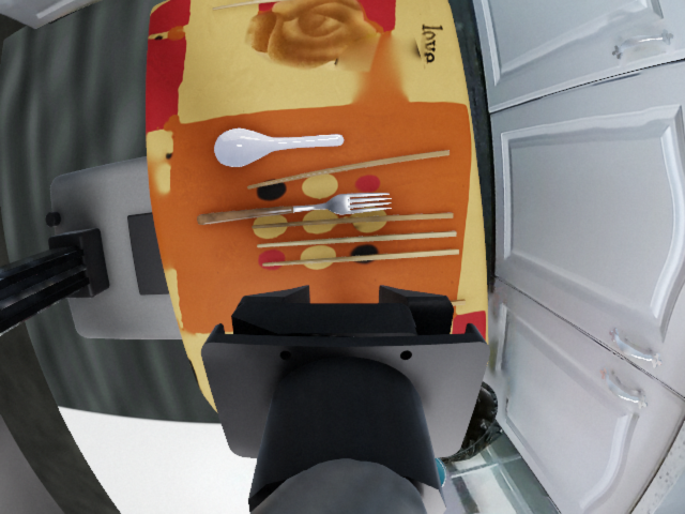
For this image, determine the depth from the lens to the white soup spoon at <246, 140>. 0.350 meters
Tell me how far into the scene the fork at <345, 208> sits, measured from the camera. 0.377 meters
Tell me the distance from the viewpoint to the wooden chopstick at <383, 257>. 0.388 meters
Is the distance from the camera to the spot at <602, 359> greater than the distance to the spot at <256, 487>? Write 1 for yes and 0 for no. 1
